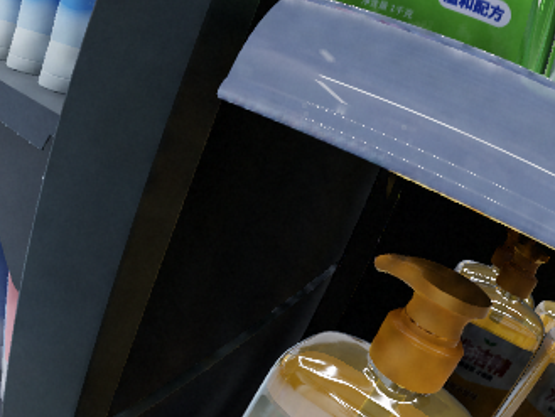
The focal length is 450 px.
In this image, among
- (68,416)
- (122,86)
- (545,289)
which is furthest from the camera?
(545,289)

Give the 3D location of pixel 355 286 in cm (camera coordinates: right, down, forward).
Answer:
(9.7, 9.6, 55.4)

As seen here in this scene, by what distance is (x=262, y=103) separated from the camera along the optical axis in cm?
11.5

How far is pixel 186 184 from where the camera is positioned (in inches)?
6.86

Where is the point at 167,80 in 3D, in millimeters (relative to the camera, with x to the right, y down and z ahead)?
(-36, -42, 142)

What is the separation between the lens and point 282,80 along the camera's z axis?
0.115m

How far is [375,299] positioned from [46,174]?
0.462 metres

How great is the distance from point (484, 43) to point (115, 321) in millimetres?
186

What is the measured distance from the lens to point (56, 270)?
176 mm

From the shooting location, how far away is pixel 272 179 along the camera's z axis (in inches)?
11.84

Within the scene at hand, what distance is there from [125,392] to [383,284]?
1.207 feet

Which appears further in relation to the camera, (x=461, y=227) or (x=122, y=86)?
(x=461, y=227)

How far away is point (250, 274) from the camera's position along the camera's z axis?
358 millimetres

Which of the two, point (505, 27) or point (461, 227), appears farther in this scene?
point (461, 227)

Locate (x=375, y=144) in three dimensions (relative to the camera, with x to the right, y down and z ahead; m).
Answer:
(0.023, -0.015, 0.105)

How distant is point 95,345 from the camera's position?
0.172m

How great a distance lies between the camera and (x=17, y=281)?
0.231 metres

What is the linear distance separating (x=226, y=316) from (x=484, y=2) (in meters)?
0.291

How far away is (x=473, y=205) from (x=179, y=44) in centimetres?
10.1

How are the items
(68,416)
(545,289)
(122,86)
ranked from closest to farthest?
(122,86) < (68,416) < (545,289)

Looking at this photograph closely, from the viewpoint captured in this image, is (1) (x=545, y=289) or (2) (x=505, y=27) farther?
(1) (x=545, y=289)

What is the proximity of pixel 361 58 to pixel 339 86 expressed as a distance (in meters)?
0.010

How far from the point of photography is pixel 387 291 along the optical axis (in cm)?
55.0
